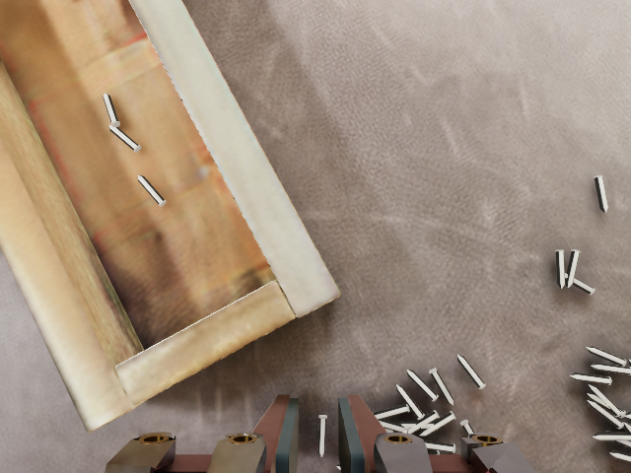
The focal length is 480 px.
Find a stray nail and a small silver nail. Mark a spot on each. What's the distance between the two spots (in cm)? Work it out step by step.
Stray nail: pixel (599, 179), depth: about 18.1 cm
Small silver nail: pixel (321, 425), depth: about 17.1 cm
Gap across the image: about 13.6 cm
Depth gap = 18.1 - 17.1 = 1.0 cm
Straight-line distance = sqrt(gap across the image^2 + depth gap^2) = sqrt(13.6^2 + 1.0^2) = 13.6 cm
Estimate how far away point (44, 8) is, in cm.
18.2
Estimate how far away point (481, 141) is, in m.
0.185
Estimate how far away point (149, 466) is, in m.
0.084
